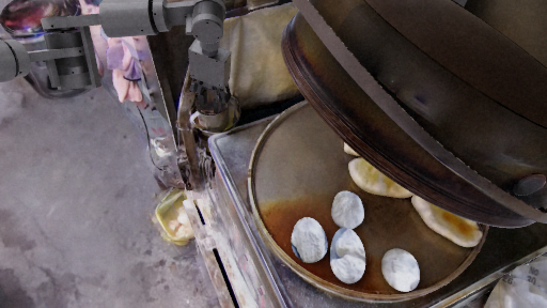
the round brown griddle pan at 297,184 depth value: 1.002m
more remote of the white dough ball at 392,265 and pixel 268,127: Pixel 268,127
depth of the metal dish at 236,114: 1.213m
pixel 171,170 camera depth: 1.822m
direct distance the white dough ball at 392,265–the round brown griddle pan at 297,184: 0.288m
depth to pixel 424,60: 0.531m
